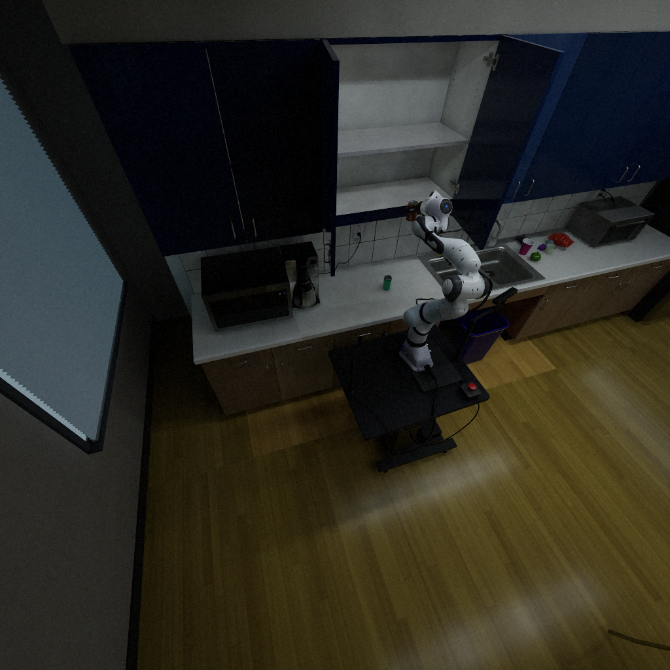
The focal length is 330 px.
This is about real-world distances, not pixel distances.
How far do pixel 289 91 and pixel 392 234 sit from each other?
1.345 m

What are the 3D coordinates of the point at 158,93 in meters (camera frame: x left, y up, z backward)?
(0.668, 0.917, -1.232)

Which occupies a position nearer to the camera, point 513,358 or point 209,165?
point 209,165

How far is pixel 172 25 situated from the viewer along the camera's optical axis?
113.3cm

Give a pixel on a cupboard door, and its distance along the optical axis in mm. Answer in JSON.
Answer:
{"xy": [169, 145], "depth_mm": 1361}

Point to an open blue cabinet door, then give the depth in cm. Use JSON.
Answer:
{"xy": [514, 116], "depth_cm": 142.5}

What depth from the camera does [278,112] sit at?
1.393m

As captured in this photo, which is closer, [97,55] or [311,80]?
[97,55]

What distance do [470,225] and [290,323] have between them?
1.245 meters

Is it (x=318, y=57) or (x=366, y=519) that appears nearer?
(x=318, y=57)

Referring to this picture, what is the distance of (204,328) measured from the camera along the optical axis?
213.9cm

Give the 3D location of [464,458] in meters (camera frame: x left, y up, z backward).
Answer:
(-0.974, -0.935, -2.451)

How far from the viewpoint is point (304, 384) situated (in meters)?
2.563

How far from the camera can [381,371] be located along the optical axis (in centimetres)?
193.2

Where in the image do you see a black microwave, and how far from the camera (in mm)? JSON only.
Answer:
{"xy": [265, 294], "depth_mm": 1969}

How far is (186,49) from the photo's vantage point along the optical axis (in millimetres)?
1169

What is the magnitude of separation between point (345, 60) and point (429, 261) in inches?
58.79

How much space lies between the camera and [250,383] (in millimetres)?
2337

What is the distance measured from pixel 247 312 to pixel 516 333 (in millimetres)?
2495

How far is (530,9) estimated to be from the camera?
55.99 inches
